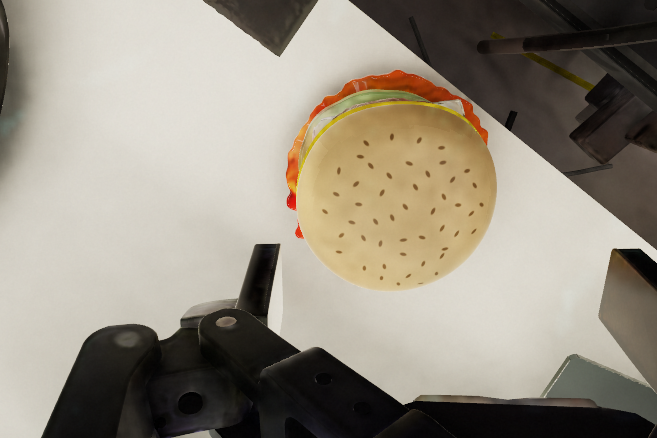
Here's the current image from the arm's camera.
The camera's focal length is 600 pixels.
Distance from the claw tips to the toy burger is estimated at 3.0 centimetres.
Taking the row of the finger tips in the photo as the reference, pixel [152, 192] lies above it.
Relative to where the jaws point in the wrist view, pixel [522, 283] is 5.0 centimetres down.
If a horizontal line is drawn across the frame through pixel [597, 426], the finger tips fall above it.
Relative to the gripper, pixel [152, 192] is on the left.
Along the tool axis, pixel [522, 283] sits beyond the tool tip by 7.9 centimetres.
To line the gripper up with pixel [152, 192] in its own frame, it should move 10.6 centimetres left and 1.2 centimetres down.
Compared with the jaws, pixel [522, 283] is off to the right.
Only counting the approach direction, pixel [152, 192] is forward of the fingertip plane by 8.4 centimetres.
